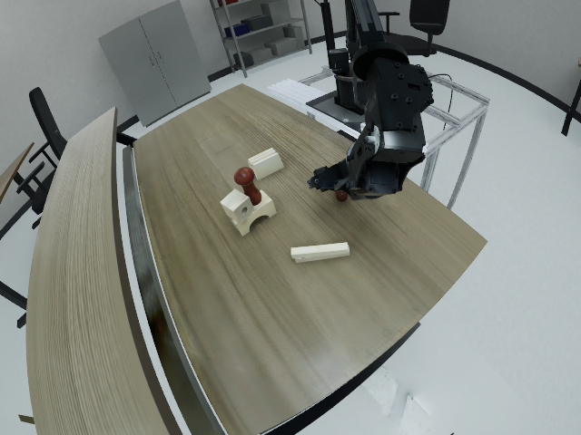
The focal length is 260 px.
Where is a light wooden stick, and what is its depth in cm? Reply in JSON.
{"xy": [301, 254], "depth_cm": 30.7}
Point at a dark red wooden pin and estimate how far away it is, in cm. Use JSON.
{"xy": [244, 175], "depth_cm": 31.5}
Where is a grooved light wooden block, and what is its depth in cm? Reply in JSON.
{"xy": [260, 166], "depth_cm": 41.6}
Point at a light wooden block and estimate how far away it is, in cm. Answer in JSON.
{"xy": [264, 206], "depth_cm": 35.6}
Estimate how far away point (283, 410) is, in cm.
21.5
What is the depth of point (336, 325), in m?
0.264
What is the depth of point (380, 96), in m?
0.156
